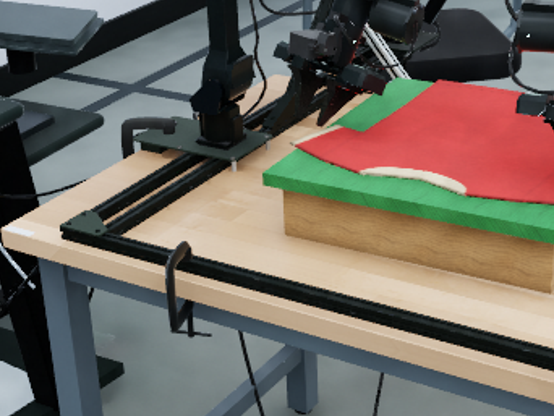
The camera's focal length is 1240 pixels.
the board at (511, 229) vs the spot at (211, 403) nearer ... board at (511, 229)
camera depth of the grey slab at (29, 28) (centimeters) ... 253
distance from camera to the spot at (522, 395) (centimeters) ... 151
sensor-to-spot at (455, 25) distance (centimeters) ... 348
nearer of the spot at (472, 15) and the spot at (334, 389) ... spot at (334, 389)
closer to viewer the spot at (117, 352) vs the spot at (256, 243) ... spot at (256, 243)
